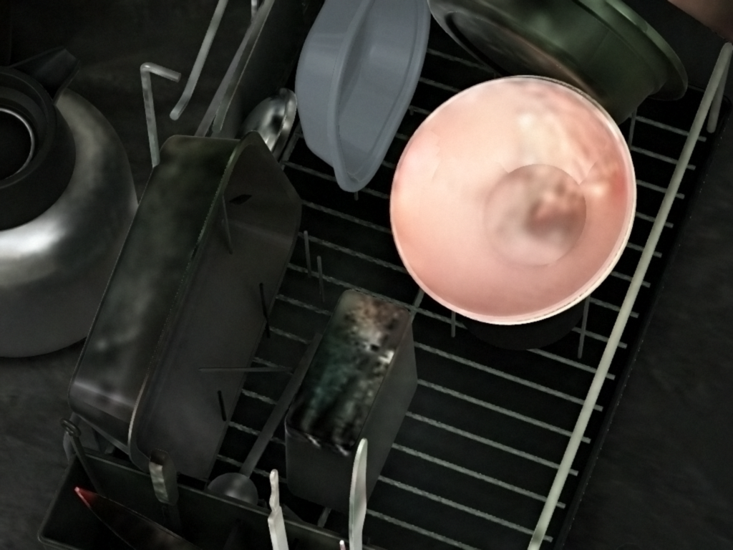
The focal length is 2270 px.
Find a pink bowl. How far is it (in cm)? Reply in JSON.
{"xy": [560, 193], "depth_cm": 137.2}
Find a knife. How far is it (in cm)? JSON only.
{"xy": [127, 522], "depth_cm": 119.7}
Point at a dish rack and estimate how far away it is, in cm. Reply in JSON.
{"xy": [723, 61], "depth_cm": 140.2}
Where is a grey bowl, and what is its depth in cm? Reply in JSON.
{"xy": [374, 51], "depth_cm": 150.1}
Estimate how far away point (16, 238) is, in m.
1.392
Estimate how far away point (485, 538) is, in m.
1.402
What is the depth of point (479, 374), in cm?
145.4
